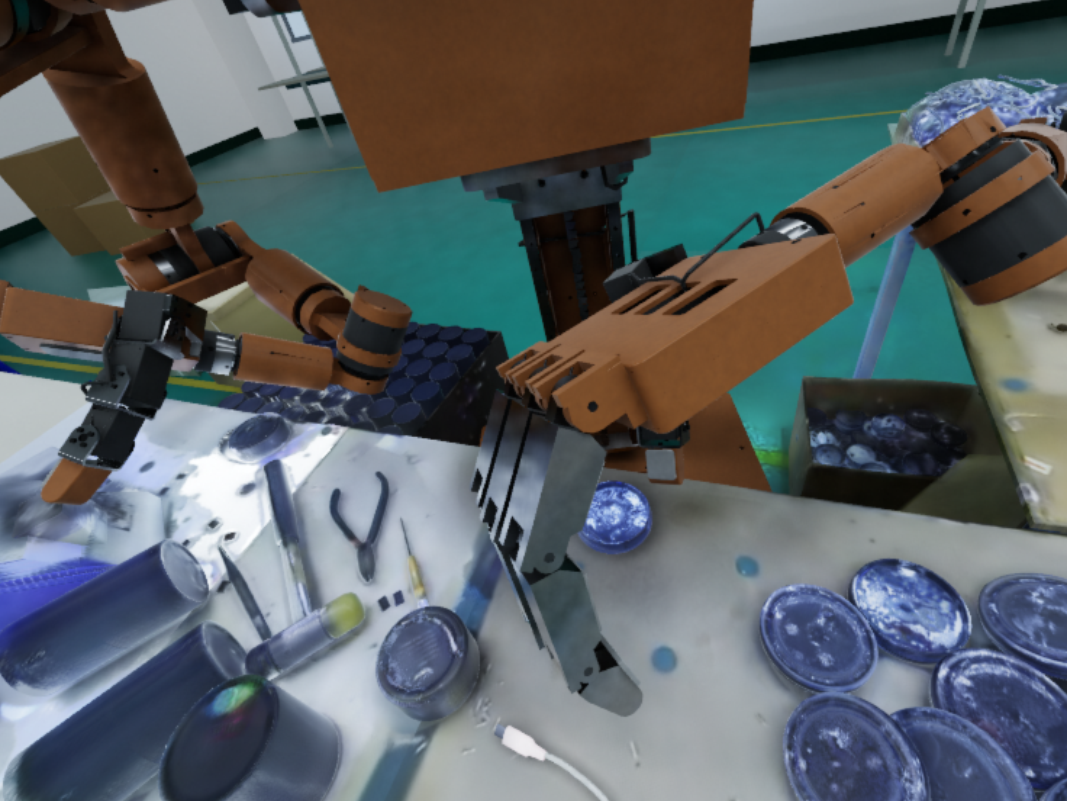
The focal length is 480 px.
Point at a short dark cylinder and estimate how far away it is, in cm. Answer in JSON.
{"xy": [408, 666], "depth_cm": 31.9}
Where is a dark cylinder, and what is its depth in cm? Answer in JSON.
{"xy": [242, 737], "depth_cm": 26.7}
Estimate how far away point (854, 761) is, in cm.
24.6
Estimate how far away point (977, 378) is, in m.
0.439
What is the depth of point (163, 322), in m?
0.387
